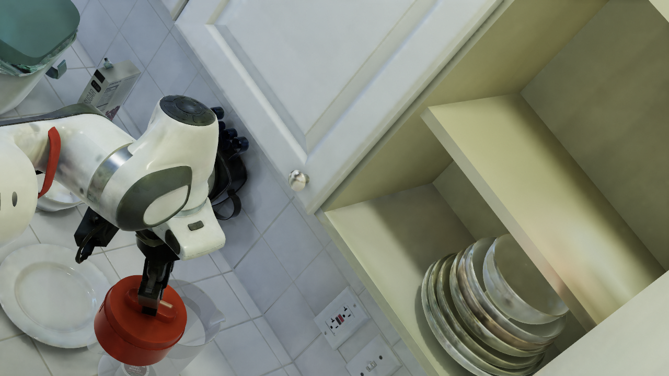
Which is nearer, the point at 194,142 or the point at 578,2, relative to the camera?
the point at 194,142

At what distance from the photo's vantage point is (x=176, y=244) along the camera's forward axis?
4.077ft

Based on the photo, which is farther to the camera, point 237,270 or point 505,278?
point 237,270

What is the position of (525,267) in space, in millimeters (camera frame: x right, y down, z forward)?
(276, 115, 1449)

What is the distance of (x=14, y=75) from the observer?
1815 millimetres

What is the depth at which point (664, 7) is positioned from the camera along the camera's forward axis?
44.54 inches

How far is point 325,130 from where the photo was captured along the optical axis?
4.662ft

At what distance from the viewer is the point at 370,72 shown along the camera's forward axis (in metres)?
1.355

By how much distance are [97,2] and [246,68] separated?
77.9 cm

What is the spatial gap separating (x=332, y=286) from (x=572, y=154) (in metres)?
0.553

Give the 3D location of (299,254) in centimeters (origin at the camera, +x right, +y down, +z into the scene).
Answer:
(-6.6, 12.6, 189.6)

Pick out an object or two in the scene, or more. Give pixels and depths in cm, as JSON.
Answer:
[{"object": "sugar carton", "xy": [116, 82], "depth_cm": 193.0}, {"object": "stacked dish", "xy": [472, 321], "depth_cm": 135.4}]

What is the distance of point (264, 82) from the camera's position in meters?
1.478

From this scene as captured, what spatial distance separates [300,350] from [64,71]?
693 mm

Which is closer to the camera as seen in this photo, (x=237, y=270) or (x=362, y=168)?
(x=362, y=168)

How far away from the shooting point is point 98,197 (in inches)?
45.15

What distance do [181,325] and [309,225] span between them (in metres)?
0.486

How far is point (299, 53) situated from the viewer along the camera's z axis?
142.2 centimetres
